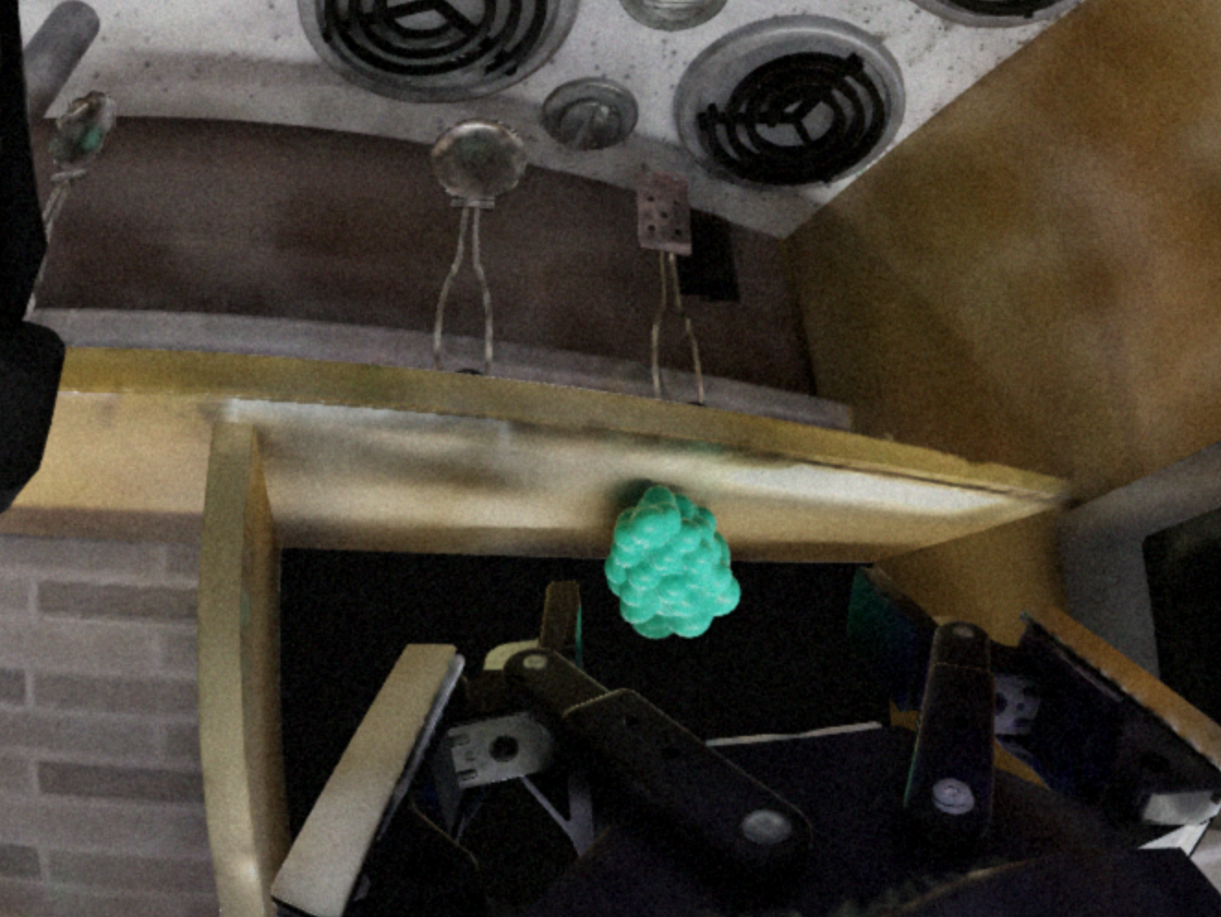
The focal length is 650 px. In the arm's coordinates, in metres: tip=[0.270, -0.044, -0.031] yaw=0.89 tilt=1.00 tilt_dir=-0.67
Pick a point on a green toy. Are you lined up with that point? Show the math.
Green toy: at (661, 580)
Where the gripper would land if lowered straight down: (702, 479)
Offset right in the picture: about -0.012 m
Offset up in the picture: about -0.016 m
Picture right, in the arm's axes = (cos(yaw), sin(yaw)) = (cos(0.89), sin(0.89)) = (0.629, 0.777)
Picture up, in the arm's axes = (-sin(yaw), cos(yaw)) = (-0.777, 0.629)
Move = offset right * picture right + offset up * picture up = -0.012 * (0.629, 0.777) + (-0.016) * (-0.777, 0.629) = (0.005, -0.019) m
Target = tip + move = (0.270, -0.044) + (0.005, -0.019) = (0.275, -0.063) m
Distance to move = sqrt(0.005^2 + (-0.019)^2) = 0.01965 m
Lined up (within 0.02 m)? 0.01965 < 0.02, so yes
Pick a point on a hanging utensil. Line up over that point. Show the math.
Hanging utensil: at (96, 117)
Where the gripper would land if lowered straight down: (702, 479)
Offset right in the picture: about -0.247 m
Offset up in the picture: about 0.032 m
Picture right, in the arm's axes = (cos(yaw), sin(yaw)) = (cos(0.89), sin(0.89)) = (0.629, 0.777)
Picture up, in the arm's axes = (-sin(yaw), cos(yaw)) = (-0.777, 0.629)
Move = offset right * picture right + offset up * picture up = -0.247 * (0.629, 0.777) + 0.032 * (-0.777, 0.629) = (-0.180, -0.172) m
Target = tip + move = (0.270, -0.044) + (-0.180, -0.172) = (0.090, -0.216) m
Distance to move = sqrt((-0.180)^2 + (-0.172)^2) = 0.249 m
Already lined up (within 0.02 m)? 0.249 >= 0.02, so no
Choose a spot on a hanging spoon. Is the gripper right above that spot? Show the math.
Hanging spoon: at (474, 154)
Where the gripper would land if lowered straight down: (702, 479)
Offset right in the picture: about -0.078 m
Offset up in the picture: about -0.045 m (measured in the arm's xy plane; from this camera angle, the point appears above the landing spot)
Picture right, in the arm's axes = (cos(yaw), sin(yaw)) = (cos(0.89), sin(0.89)) = (0.629, 0.777)
Picture up, in the arm's axes = (-sin(yaw), cos(yaw)) = (-0.777, 0.629)
Move = offset right * picture right + offset up * picture up = -0.078 * (0.629, 0.777) + (-0.045) * (-0.777, 0.629) = (-0.014, -0.089) m
Target = tip + move = (0.270, -0.044) + (-0.014, -0.089) = (0.256, -0.133) m
Distance to move = sqrt((-0.014)^2 + (-0.089)^2) = 0.090 m
Lined up (within 0.02 m)? 0.090 >= 0.02, so no
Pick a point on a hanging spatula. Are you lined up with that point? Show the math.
Hanging spatula: at (664, 200)
Where the gripper would land if lowered straight down: (702, 479)
Offset right in the picture: about 0.013 m (measured in the arm's xy plane; from this camera angle, the point appears left of the landing spot)
Offset up in the picture: about -0.080 m (measured in the arm's xy plane; from this camera angle, the point appears above the landing spot)
Picture right, in the arm's axes = (cos(yaw), sin(yaw)) = (cos(0.89), sin(0.89)) = (0.629, 0.777)
Picture up, in the arm's axes = (-sin(yaw), cos(yaw)) = (-0.777, 0.629)
Move = offset right * picture right + offset up * picture up = 0.013 * (0.629, 0.777) + (-0.080) * (-0.777, 0.629) = (0.070, -0.040) m
Target = tip + move = (0.270, -0.044) + (0.070, -0.040) = (0.340, -0.084) m
Distance to move = sqrt(0.070^2 + (-0.040)^2) = 0.081 m
Lined up (within 0.02 m)? 0.081 >= 0.02, so no
